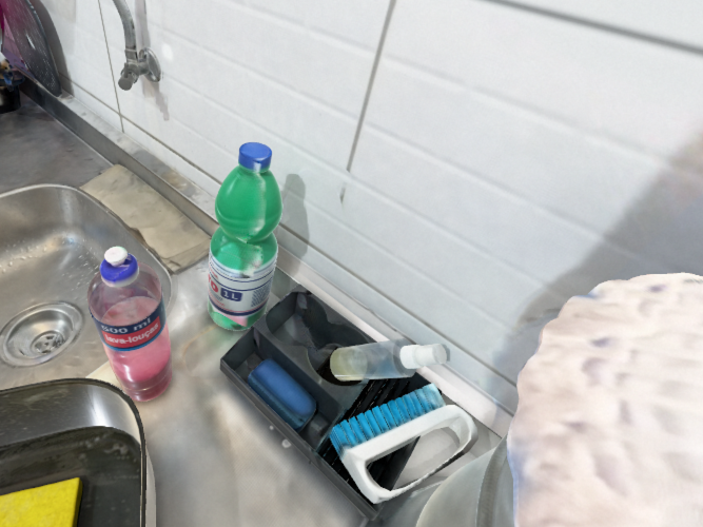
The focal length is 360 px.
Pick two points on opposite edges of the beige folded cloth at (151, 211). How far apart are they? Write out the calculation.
Real size ≈ 8.3 cm
Edges: (135, 229), (164, 197)
Size in the image = √((164 − 135)² + (229 − 197)²) = 43 px
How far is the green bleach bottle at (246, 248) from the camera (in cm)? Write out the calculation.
Real size ≈ 8.5 cm
Edges: (209, 244), (278, 252)
Size in the image = √((278 − 209)² + (252 − 244)²) = 69 px
Distance = focal length × real size ÷ size in the image = 360 × 8.5 ÷ 69 = 44.3 cm
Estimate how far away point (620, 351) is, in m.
0.142
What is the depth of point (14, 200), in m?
0.688
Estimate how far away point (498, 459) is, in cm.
21.5
